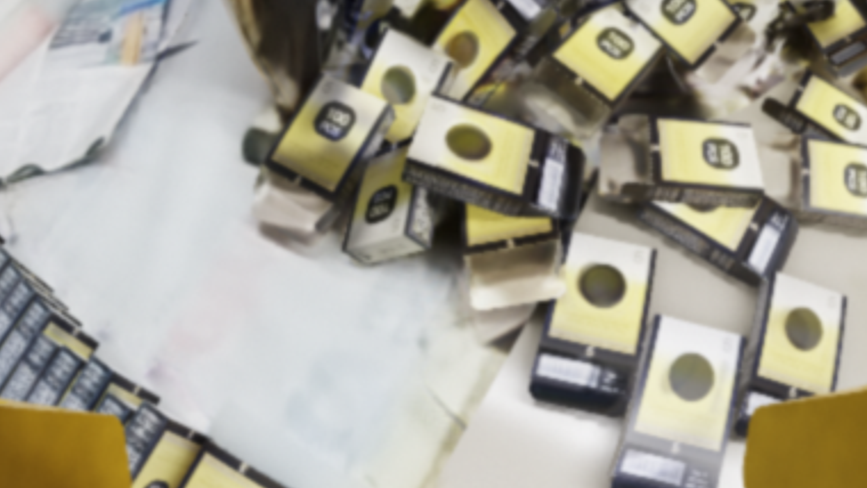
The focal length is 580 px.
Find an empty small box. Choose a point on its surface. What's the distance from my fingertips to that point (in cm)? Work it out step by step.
Where the fingertips would meet: at (447, 469), depth: about 7.5 cm
Empty small box: at (525, 249), depth: about 30.1 cm
Forward = object depth - fingertip depth = 30.1 - 7.5 = 22.6 cm
Right of the fingertips: about 5.7 cm
Down from the fingertips: about -0.2 cm
Straight-line distance = sqrt(forward^2 + right^2 + down^2) = sqrt(22.6^2 + 5.7^2 + (-0.2)^2) = 23.3 cm
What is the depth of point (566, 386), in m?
0.251
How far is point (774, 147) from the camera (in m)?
0.316
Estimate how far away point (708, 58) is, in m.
0.337
